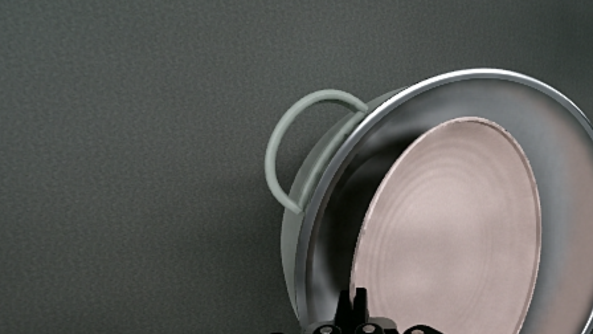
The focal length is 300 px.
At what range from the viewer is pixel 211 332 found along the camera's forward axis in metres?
0.291

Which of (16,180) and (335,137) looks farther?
(16,180)

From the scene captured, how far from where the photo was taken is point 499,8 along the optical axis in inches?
12.17

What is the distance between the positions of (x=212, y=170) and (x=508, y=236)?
0.271 m

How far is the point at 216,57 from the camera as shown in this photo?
0.959ft

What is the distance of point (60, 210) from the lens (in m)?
0.285

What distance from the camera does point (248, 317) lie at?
0.960 feet

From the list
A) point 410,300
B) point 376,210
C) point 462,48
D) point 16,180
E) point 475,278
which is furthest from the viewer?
point 462,48

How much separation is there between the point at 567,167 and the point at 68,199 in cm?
39.9

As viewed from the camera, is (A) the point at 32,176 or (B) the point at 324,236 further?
(A) the point at 32,176

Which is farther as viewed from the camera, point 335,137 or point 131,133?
point 131,133

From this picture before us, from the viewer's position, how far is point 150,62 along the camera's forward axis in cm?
29.0

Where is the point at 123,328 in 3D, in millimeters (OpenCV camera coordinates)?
(-145, 147, 287)

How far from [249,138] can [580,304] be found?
0.312 metres

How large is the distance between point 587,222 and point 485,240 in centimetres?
7.8

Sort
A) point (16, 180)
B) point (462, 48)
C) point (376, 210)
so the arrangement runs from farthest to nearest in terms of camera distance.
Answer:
point (462, 48) → point (16, 180) → point (376, 210)

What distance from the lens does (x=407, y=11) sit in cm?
30.3

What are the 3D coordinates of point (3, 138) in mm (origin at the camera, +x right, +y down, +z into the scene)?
(-210, -15, 284)

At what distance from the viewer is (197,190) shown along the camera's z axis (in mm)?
291

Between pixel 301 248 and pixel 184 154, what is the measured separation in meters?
0.170

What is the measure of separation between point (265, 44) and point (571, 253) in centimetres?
32.2

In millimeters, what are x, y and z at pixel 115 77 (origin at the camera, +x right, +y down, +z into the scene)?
(-134, -65, 288)

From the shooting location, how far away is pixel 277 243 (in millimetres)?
295
